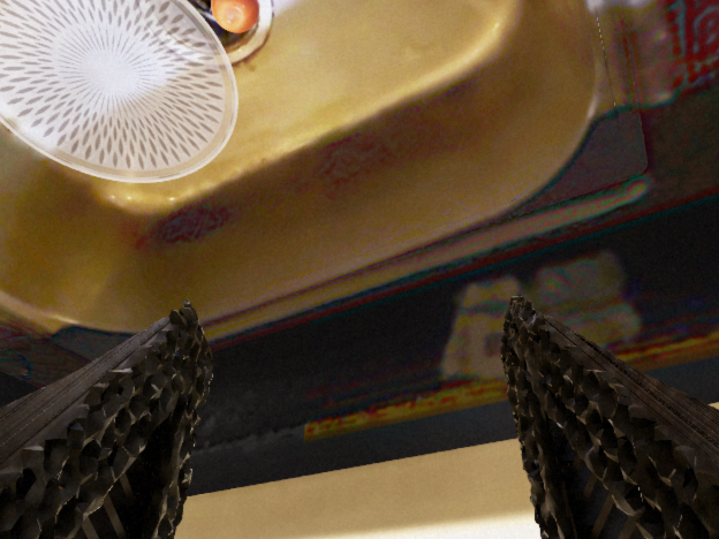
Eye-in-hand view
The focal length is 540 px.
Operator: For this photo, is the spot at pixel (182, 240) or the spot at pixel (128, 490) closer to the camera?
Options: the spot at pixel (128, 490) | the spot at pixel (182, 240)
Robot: the spot at pixel (128, 490)
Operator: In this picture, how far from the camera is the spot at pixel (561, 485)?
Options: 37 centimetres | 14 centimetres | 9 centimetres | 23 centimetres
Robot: 9 centimetres
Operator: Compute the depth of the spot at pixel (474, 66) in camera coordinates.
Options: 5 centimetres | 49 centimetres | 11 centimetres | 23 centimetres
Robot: 49 centimetres
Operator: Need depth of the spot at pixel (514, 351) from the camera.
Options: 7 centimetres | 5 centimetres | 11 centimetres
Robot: 11 centimetres
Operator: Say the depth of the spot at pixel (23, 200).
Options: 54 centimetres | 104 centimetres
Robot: 54 centimetres
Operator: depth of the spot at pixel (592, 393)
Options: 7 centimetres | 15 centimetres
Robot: 7 centimetres
